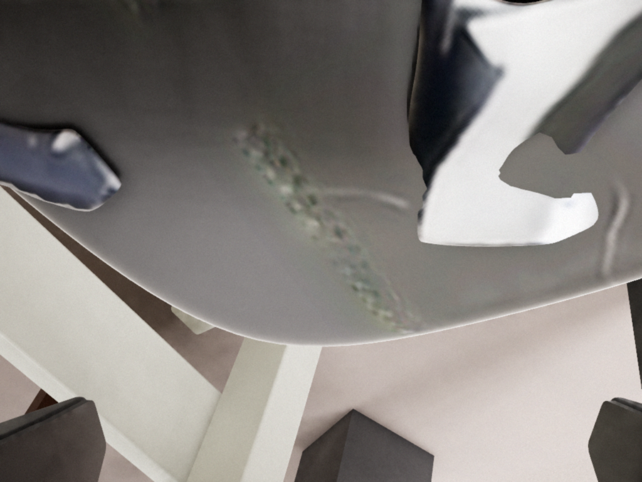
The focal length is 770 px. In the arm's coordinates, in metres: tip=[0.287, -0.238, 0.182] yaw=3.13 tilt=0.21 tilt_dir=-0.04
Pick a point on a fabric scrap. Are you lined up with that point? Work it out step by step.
Fabric scrap: pixel (562, 90)
Where the gripper would land: (424, 85)
Gap right in the image ~ 0.033 m
Gap up in the image ~ 0.003 m
Image right, in the arm's axes = (cos(yaw), sin(yaw)) = (cos(3.13), sin(3.13)) = (-1.000, 0.012)
Image up, in the arm's axes = (-sin(yaw), cos(yaw)) = (-0.012, -1.000)
Move = gap right * image right + gap up * image up = 0.033 * (-1.000, 0.012) + 0.003 * (-0.012, -1.000) = (-0.033, -0.003) m
Target = tip + move = (0.287, -0.238) + (-0.033, -0.003) = (0.254, -0.241) m
Distance to move = sqrt((-0.033)**2 + (-0.003)**2) = 0.033 m
Lined up (within 0.02 m)? 0.033 >= 0.02, so no
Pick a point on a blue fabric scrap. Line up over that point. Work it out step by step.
Blue fabric scrap: pixel (63, 166)
Where the gripper would land: (424, 85)
Gap right in the image ~ -0.108 m
Gap up in the image ~ -0.037 m
Image right, in the arm's axes = (cos(yaw), sin(yaw)) = (cos(3.13), sin(3.13)) = (-1.000, 0.012)
Image up, in the arm's axes = (-sin(yaw), cos(yaw)) = (-0.012, -1.000)
Move = gap right * image right + gap up * image up = -0.108 * (-1.000, 0.012) + (-0.037) * (-0.012, -1.000) = (0.108, 0.036) m
Target = tip + move = (0.287, -0.238) + (0.108, 0.036) = (0.395, -0.202) m
Distance to move = sqrt(0.108**2 + 0.036**2) = 0.114 m
Lined up to begin with (within 0.02 m)? 0.114 >= 0.02, so no
